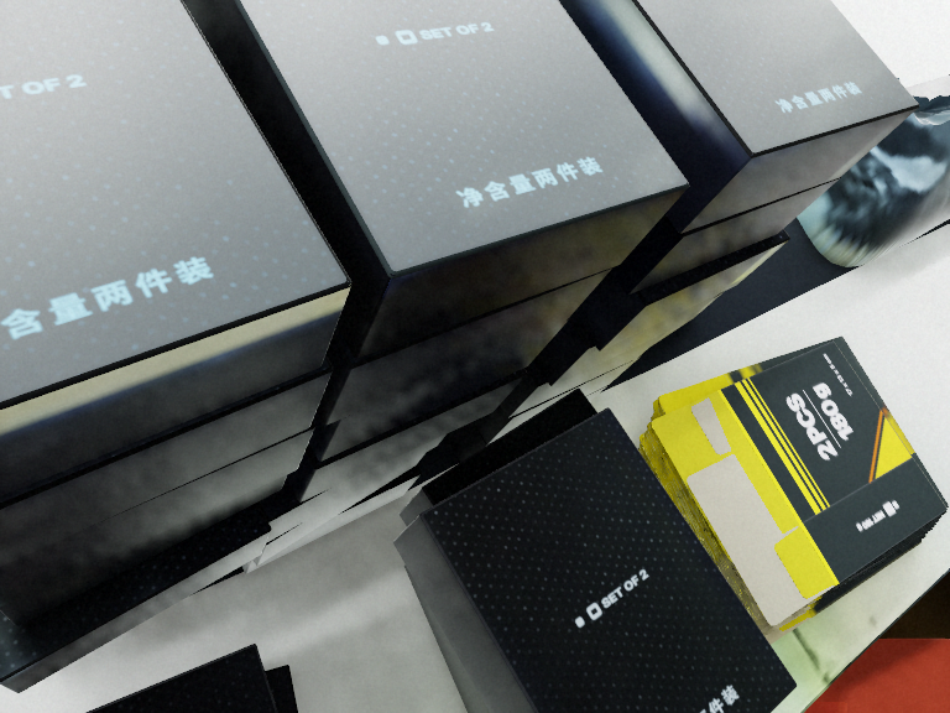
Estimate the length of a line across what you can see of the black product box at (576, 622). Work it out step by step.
True span: about 13.8 cm
Opposite edges: (472, 683), (706, 549)
Apparent span = sqrt((706 - 472)^2 + (683 - 549)^2) = 270 px
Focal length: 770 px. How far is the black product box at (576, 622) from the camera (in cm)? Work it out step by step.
Depth = focal length * true span / apparent span = 770 * 13.8 / 270 = 39.4 cm
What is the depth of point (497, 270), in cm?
25.8
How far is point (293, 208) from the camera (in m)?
0.22
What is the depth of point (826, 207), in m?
0.88
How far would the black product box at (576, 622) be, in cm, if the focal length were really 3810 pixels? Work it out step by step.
Depth = focal length * true span / apparent span = 3810 * 13.8 / 270 = 194.7 cm
